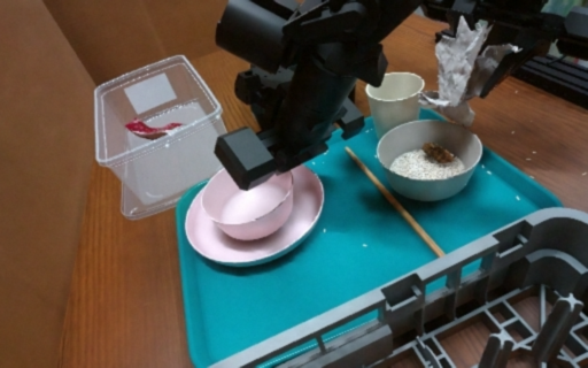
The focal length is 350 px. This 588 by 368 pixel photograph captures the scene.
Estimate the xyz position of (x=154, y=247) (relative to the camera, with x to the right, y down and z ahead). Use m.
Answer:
(-0.190, 0.087, 0.483)

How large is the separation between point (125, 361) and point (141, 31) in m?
0.83

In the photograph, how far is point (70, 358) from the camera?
38.5 centimetres

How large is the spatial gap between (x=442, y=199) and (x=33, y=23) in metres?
0.80

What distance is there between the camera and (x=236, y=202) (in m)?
0.49

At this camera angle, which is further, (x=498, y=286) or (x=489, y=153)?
(x=489, y=153)

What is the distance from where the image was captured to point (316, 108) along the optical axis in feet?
1.10

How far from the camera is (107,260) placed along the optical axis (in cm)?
48.5

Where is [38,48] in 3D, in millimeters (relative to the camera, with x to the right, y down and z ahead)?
(-476, -252, 661)

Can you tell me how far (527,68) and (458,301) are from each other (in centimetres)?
44.0

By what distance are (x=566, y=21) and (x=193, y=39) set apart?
0.87m

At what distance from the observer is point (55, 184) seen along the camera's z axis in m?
0.53

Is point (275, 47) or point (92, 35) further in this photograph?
point (92, 35)

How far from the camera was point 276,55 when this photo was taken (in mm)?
305

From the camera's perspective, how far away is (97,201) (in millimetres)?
593

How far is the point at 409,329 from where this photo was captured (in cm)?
32.5

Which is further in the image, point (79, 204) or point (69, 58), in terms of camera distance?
point (69, 58)
